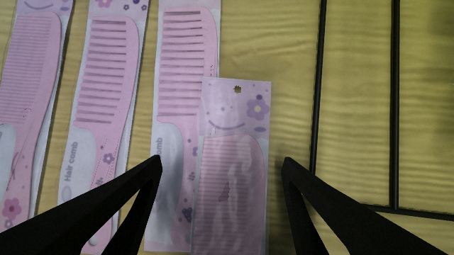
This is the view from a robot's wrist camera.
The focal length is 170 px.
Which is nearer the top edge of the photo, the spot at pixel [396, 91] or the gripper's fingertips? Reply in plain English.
The spot at pixel [396, 91] is nearer the top of the photo than the gripper's fingertips.
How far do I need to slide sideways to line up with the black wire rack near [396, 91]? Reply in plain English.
Best guess: 138 mm to the right.
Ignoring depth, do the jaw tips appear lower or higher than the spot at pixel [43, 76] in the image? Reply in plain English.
In the image, the jaw tips appear lower than the spot at pixel [43, 76].
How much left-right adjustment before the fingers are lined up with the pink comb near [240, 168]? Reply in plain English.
Roughly 14 mm to the right.
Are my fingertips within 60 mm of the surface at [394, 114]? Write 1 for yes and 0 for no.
0
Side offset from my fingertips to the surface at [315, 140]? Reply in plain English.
I'd say 74 mm to the right.
